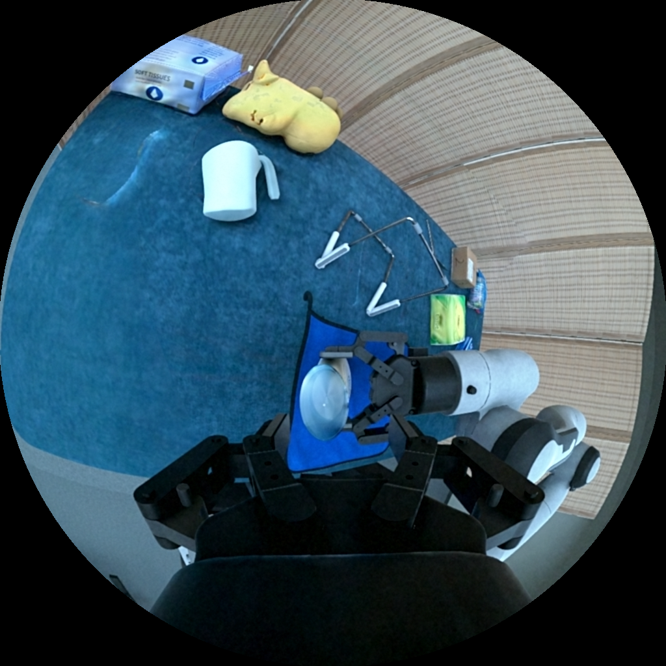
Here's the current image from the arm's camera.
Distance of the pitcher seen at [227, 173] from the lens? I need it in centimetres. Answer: Measured from the camera, the pitcher seen at [227, 173] is 21.1 cm away.
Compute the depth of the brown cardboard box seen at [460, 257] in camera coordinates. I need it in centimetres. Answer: From the lens, the brown cardboard box seen at [460, 257] is about 63.2 cm away.
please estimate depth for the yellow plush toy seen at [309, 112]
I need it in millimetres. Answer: The yellow plush toy seen at [309, 112] appears at a camera distance of 248 mm.
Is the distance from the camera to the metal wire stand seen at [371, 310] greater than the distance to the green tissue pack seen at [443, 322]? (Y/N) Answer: N
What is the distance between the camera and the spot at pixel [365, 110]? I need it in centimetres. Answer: The camera is separated from the spot at pixel [365, 110] by 68.1 cm.
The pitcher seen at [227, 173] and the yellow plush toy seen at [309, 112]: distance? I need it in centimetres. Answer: The estimated distance from the yellow plush toy seen at [309, 112] to the pitcher seen at [227, 173] is 19.0 cm.
